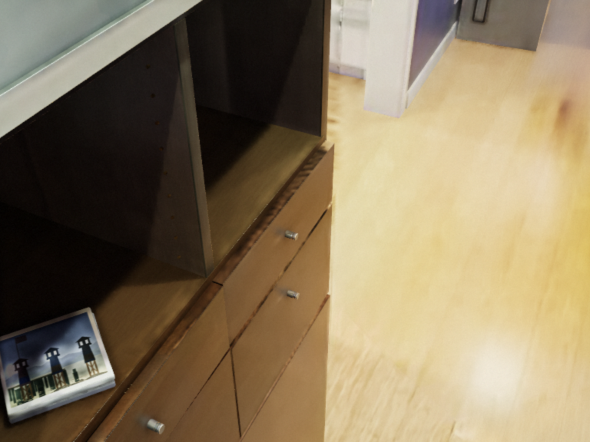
Input: What's the depth of the drawer at pixel 260,349 in this frame? I need it in inches.
Output: 39.3 in
Input: What's the depth of the spot at pixel 217,306 in this frame? I need it in inches.
Output: 31.9 in
Input: What's the depth of the spot at pixel 81,67 in this frame? I need it in inches.
Output: 18.5 in
Input: What's the depth of the spot at pixel 5,150 in this frame? I need it in inches.
Output: 32.8 in
Input: What's the depth of the spot at pixel 171,372 in this frame? I need it in inches.
Output: 29.2 in
Input: What's the depth of the spot at pixel 135,411 in this frame? I need it in inches.
Output: 27.1 in
Input: By how much does the camera's distance to the spot at pixel 541,354 exceed its distance to the spot at pixel 108,89? I need it in inches.
Output: 54.7 in
Input: Next, the distance between the drawer at pixel 260,349 and the spot at pixel 541,354. I need it in inches.
Output: 53.8 in
